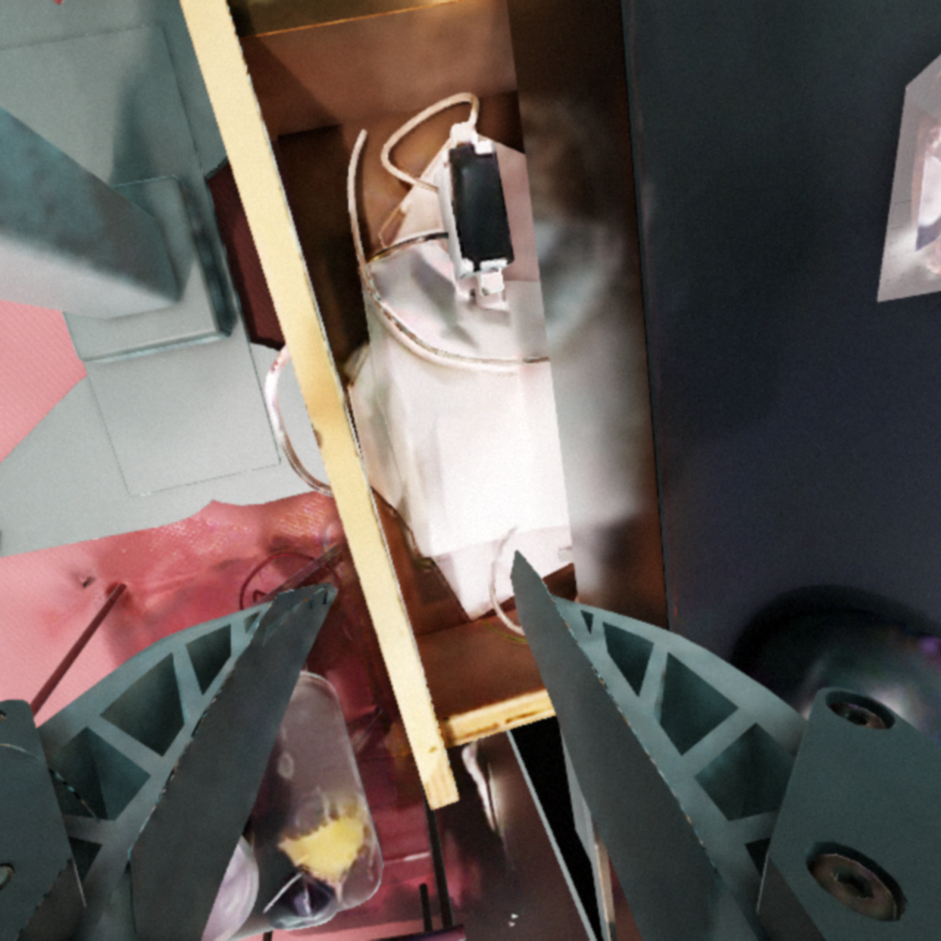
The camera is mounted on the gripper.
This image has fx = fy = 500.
Does the robot need to move its hand up or down, as its camera sees things, to point at the black charger?
up

Measure how far pixel (287, 333) is from the gripper's fingertips. (in millimeters)
123 mm

Left or right of the claw is the black charger?
right

What's the approach distance from the fingertips to the black charger (millimeters)?
169 mm

